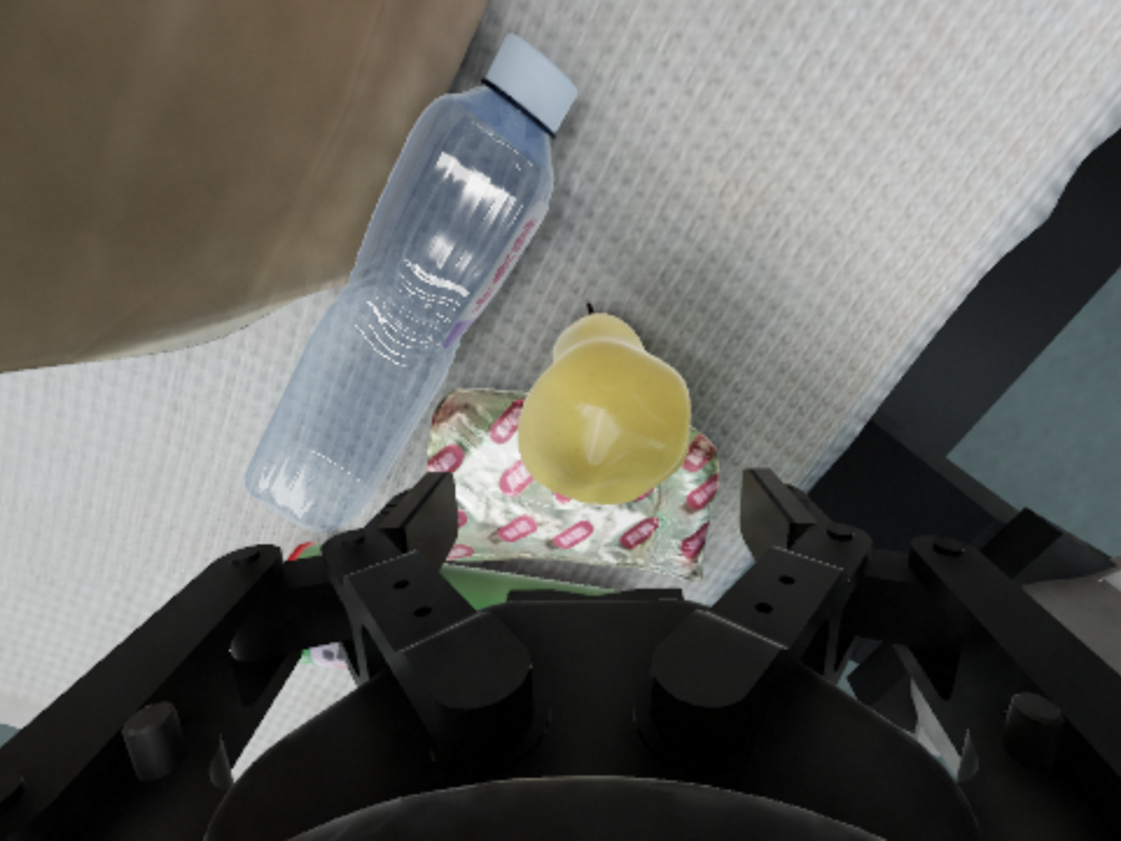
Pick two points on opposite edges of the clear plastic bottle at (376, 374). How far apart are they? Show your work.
True span ≈ 21.1 cm
Edges: (301, 526), (515, 98)
Span in pixels = √((515 - 301)² + (526 - 98)²) = 479 px
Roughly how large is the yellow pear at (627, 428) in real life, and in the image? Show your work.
True span ≈ 6.7 cm
Edges: (539, 378), (683, 461)
Span in pixels = √((683 - 539)² + (461 - 378)²) = 166 px
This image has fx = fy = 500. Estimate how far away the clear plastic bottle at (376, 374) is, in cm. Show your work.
Depth = focal length · true span / span in pixels = 500 · 21.1 / 479 = 22.0 cm
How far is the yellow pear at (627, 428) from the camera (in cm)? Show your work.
Depth = focal length · true span / span in pixels = 500 · 6.7 / 166 = 20.2 cm
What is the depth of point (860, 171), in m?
0.232
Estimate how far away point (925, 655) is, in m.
0.097
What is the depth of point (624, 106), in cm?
22.2
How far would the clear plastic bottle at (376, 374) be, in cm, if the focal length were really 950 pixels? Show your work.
Depth = focal length · true span / span in pixels = 950 · 21.1 / 479 = 41.8 cm
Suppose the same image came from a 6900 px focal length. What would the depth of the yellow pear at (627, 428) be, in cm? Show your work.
Depth = focal length · true span / span in pixels = 6900 · 6.7 / 166 = 278.5 cm
